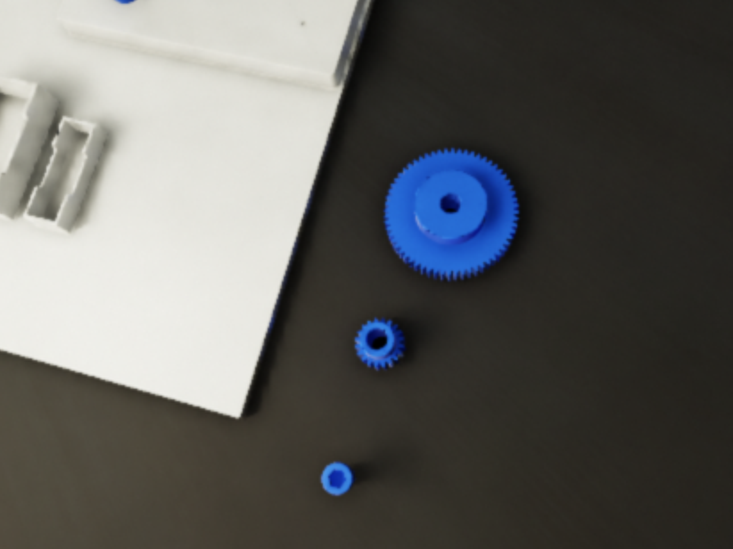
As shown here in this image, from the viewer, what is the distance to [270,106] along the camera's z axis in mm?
371

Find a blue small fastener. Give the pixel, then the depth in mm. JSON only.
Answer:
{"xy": [345, 476], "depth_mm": 302}

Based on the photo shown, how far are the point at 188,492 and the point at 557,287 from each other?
0.19 metres

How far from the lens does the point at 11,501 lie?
34.4cm

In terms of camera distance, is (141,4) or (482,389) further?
(141,4)

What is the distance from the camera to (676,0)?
1.206ft

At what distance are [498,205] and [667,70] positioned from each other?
111mm

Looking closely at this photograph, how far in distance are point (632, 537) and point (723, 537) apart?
0.04 metres

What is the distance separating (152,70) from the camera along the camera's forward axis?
1.258ft

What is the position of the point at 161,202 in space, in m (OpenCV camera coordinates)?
(-0.101, -0.035, 0.364)

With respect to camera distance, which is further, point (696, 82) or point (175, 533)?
point (696, 82)

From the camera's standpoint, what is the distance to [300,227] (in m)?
0.35

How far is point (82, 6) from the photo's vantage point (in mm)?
382

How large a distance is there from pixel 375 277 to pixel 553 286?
0.08 metres

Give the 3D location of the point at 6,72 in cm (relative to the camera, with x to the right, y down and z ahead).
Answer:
(-19.0, -10.7, 39.3)

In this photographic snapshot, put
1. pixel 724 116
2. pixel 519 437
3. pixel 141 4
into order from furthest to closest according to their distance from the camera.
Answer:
pixel 141 4
pixel 724 116
pixel 519 437

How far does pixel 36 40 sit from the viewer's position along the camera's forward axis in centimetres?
39.6

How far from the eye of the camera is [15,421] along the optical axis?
1.158 feet
